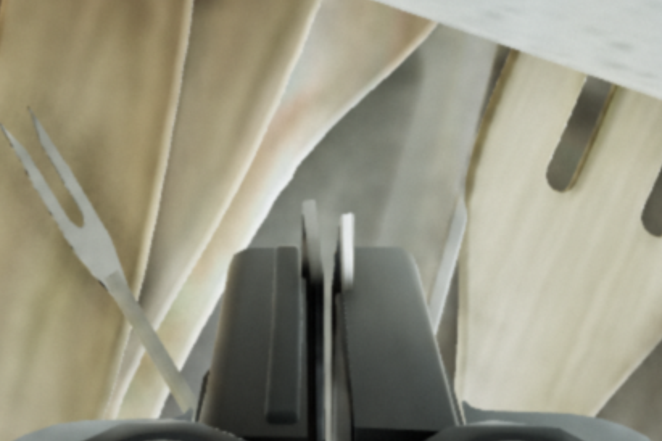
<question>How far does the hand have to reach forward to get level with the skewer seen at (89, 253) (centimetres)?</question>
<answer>approx. 10 centimetres</answer>
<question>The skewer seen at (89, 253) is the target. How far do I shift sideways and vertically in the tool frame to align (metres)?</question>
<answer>0.04 metres to the left; 0.02 metres down</answer>
